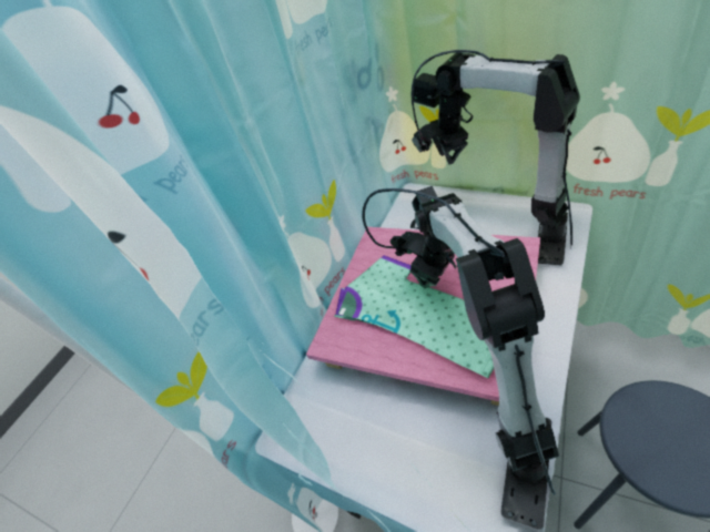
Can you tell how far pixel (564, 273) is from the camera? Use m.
1.04
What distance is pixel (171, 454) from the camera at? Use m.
1.79
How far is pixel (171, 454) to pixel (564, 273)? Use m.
1.76
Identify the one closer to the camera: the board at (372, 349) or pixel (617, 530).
board at (372, 349)
